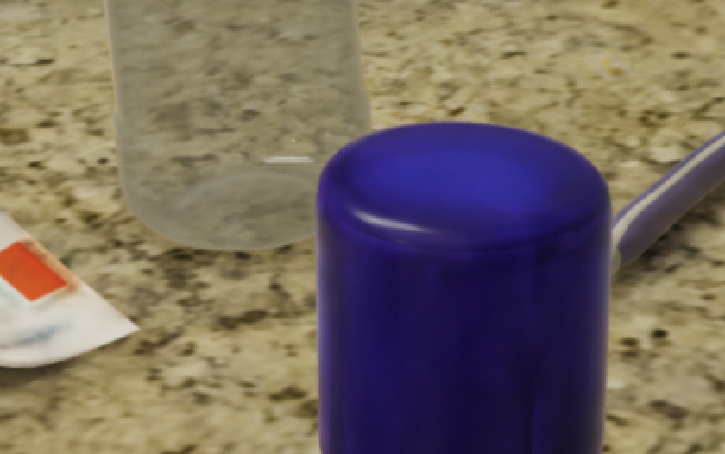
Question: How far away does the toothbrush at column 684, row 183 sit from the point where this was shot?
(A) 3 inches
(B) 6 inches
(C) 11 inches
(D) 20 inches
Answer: D

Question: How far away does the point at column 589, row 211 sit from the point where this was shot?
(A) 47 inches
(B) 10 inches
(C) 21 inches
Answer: B

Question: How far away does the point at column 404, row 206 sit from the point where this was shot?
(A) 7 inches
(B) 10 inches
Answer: B

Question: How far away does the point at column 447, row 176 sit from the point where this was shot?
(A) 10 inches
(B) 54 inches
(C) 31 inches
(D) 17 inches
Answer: A

